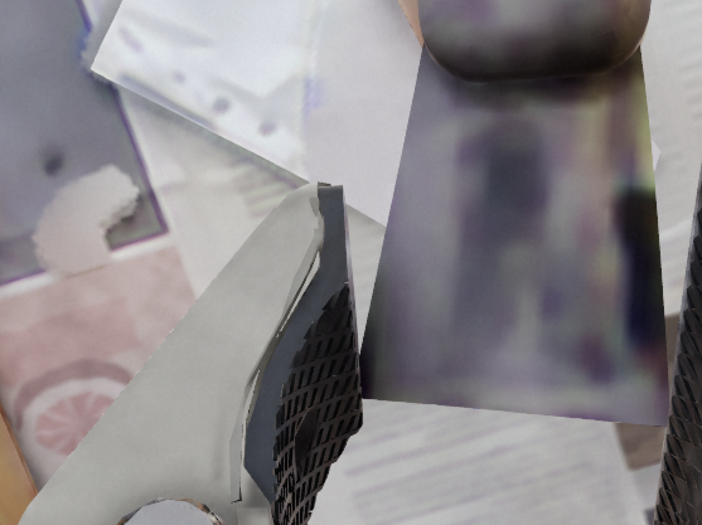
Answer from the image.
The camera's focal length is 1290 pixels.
Point (277, 297) — depth? No need to be exact. Don't use digits.

Eleven centimetres

Of point (148, 394) and point (605, 320), which has the smaller depth?

Point (148, 394)

How much distance separates the camera from point (618, 317)? No need to be exact. Don't use digits.

Thirteen centimetres

What's the distance from my viewpoint to point (291, 261)? No need to be exact. Don't use digits.

Eleven centimetres

For this photo, is point (581, 208) or point (211, 130) closer to the camera?

Point (581, 208)

how far apart point (618, 317) and point (277, 297)
No need to be exact. Don't use digits.

Four centimetres

